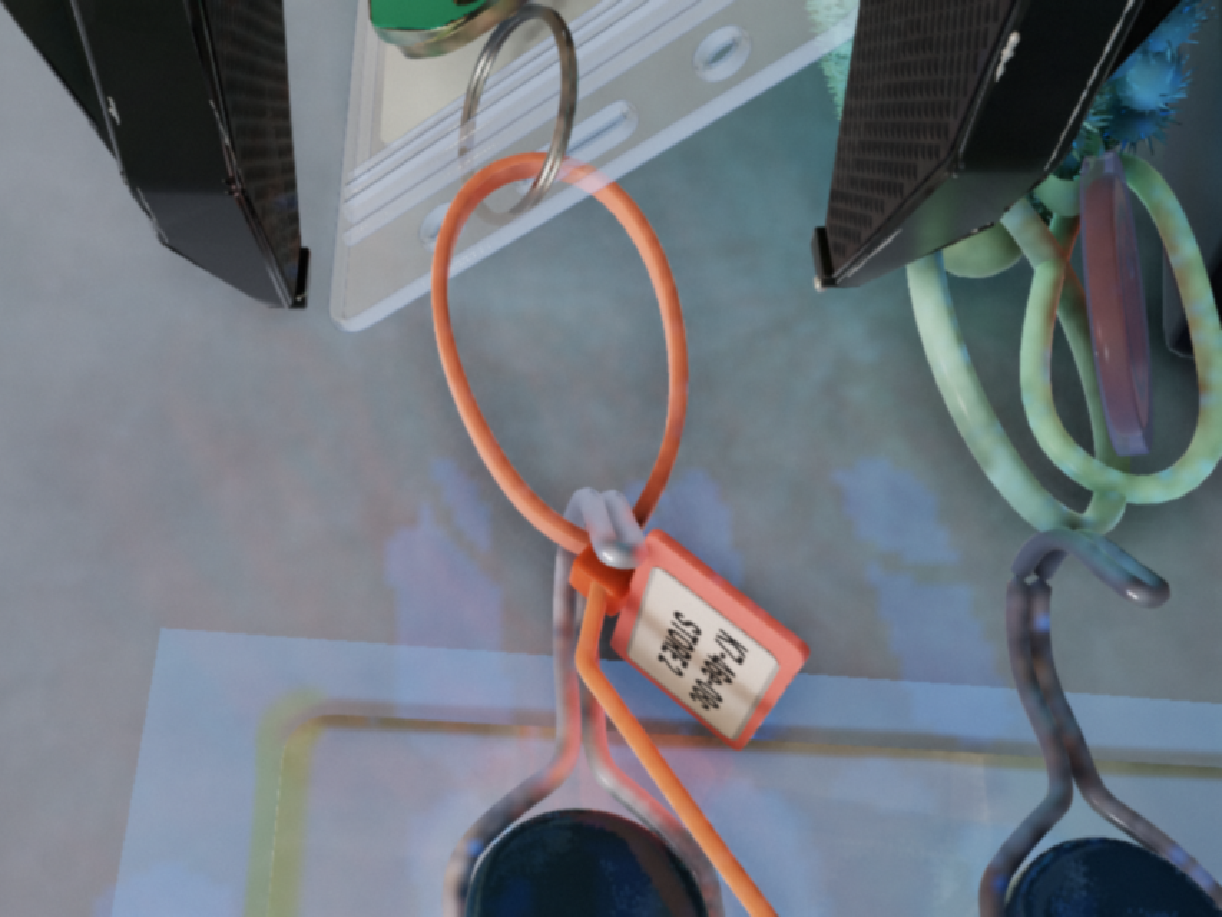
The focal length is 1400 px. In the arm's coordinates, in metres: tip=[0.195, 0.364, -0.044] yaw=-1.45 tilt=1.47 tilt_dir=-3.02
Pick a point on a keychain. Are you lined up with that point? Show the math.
Keychain: at (493, 135)
Where the gripper would land if lowered vertically: (555, 138)
Gap right in the picture ≈ -0.006 m
Gap up in the picture ≈ -0.007 m
Picture right, in the arm's axes = (cos(yaw), sin(yaw)) = (cos(-1.45), sin(-1.45)) = (0.121, -0.993)
Picture up, in the arm's axes = (-sin(yaw), cos(yaw)) = (0.993, 0.121)
Move = gap right × picture right + gap up × picture up = -0.006 × (0.121, -0.993) + (-0.007) × (0.993, 0.121) = (-0.008, 0.005) m
Target = tip + move = (0.195, 0.364) + (-0.008, 0.005) = (0.187, 0.369) m
Length of the move = √((-0.008)² + 0.005²) = 0.009 m
Lined up (within 0.02 m)? 0.009 < 0.02, so yes
